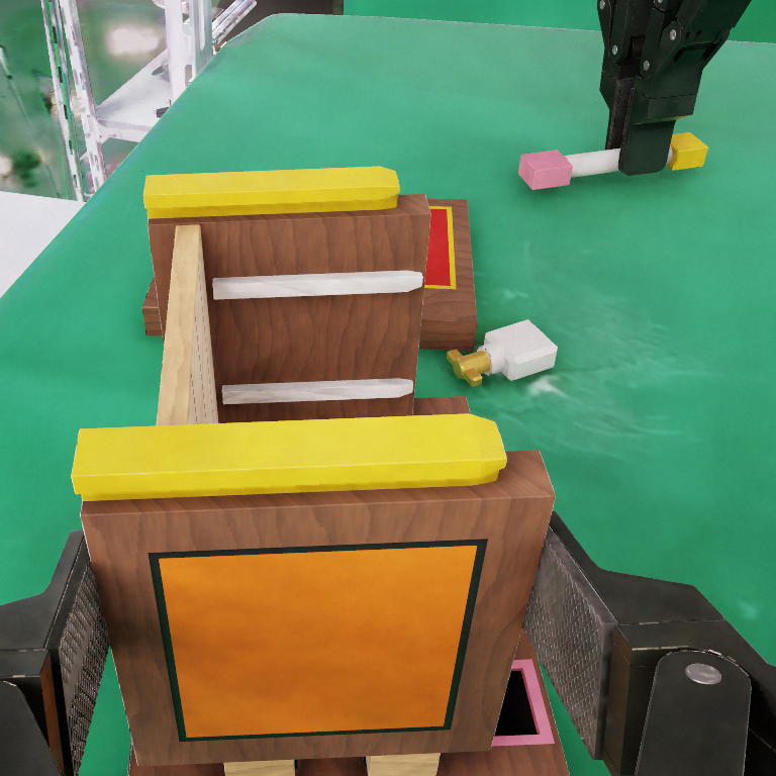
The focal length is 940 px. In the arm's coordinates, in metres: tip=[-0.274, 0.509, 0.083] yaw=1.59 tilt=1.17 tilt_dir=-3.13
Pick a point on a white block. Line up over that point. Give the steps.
White block: pixel (514, 356)
Spot straight below the gripper: (312, 732)
Offset right in the picture ≈ 0.081 m
Offset up in the picture ≈ 0.145 m
Picture right, in the arm's axes = (cos(yaw), sin(yaw)) = (cos(1.59), sin(1.59)) = (-0.019, 1.000)
Picture up, in the arm's axes = (-sin(yaw), cos(yaw)) = (-1.000, -0.019)
Move = offset right * picture right + offset up * picture up = 0.081 * (-0.019, 1.000) + 0.145 * (-1.000, -0.019) = (-0.147, 0.078) m
Target = tip + move = (-0.274, 0.509) + (-0.147, 0.078) = (-0.421, 0.587) m
Length of the move = sqrt((-0.147)^2 + 0.078^2) = 0.166 m
Lined up before the move (within 0.02 m)? 0.166 >= 0.02, so no
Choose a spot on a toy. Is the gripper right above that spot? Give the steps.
Toy: pixel (548, 173)
Spot straight below the gripper: (312, 732)
Offset right in the picture ≈ 0.122 m
Offset up in the picture ≈ 0.262 m
Picture right, in the arm's axes = (cos(yaw), sin(yaw)) = (cos(1.59), sin(1.59)) = (-0.019, 1.000)
Picture up, in the arm's axes = (-sin(yaw), cos(yaw)) = (-1.000, -0.019)
Move = offset right * picture right + offset up * picture up = 0.122 * (-0.019, 1.000) + 0.262 * (-1.000, -0.019) = (-0.264, 0.117) m
Target = tip + move = (-0.274, 0.509) + (-0.264, 0.117) = (-0.538, 0.626) m
Length of the move = sqrt((-0.264)^2 + 0.117^2) = 0.289 m
Lined up (within 0.02 m)? 0.289 >= 0.02, so no
